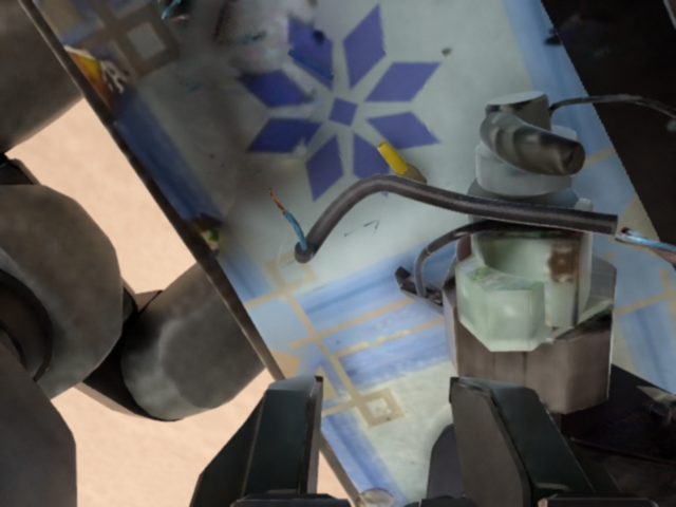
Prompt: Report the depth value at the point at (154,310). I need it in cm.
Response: 46.6

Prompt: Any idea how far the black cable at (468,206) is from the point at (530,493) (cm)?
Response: 14.6

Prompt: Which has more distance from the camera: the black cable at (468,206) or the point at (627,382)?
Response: point at (627,382)

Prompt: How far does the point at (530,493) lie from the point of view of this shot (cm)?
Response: 8.1

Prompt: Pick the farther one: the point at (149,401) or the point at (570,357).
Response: point at (149,401)

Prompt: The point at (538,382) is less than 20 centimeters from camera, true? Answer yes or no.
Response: No.

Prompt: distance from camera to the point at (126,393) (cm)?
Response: 46.1

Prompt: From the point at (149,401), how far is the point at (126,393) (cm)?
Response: 1.8

